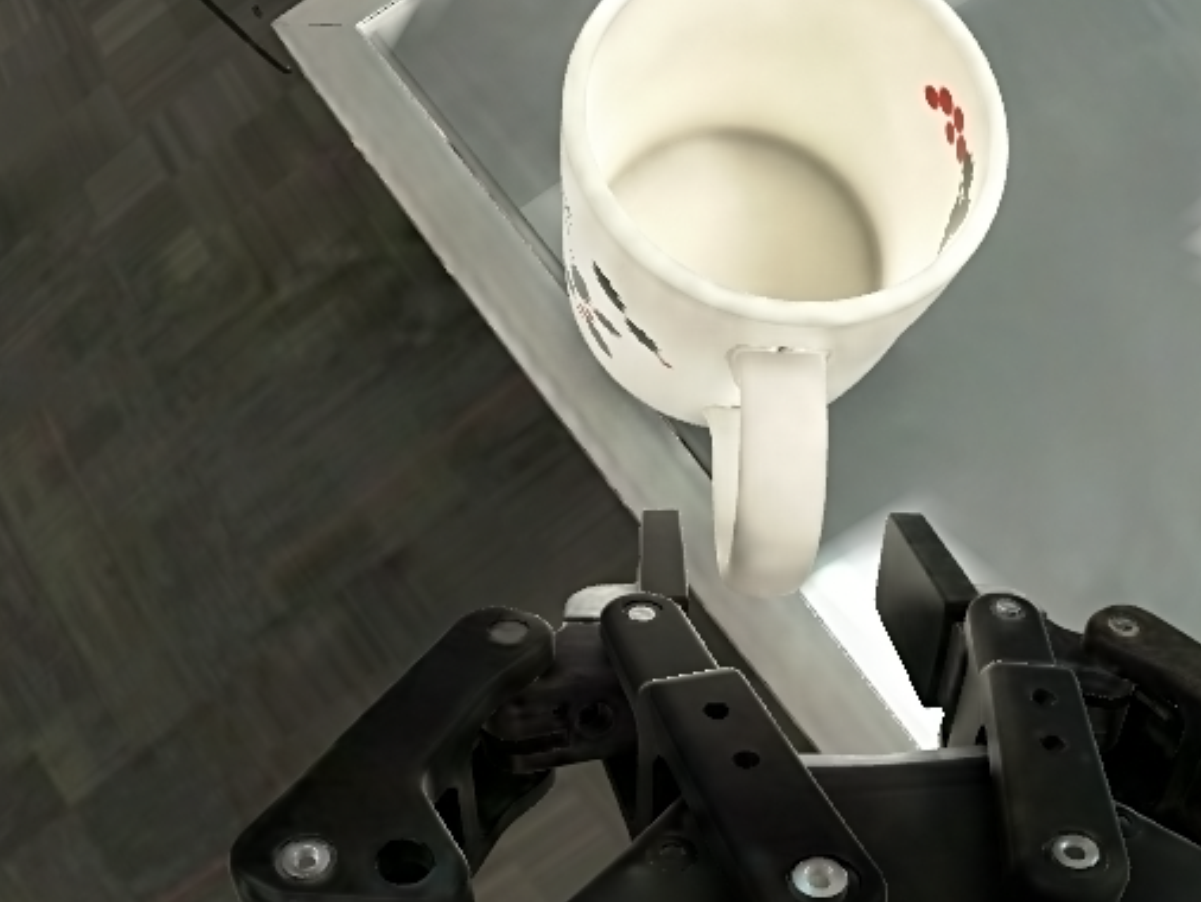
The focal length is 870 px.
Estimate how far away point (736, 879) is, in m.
0.072
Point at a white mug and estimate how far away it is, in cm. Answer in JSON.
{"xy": [808, 210], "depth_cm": 25.7}
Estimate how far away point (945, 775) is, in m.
0.091
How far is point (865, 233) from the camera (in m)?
0.256
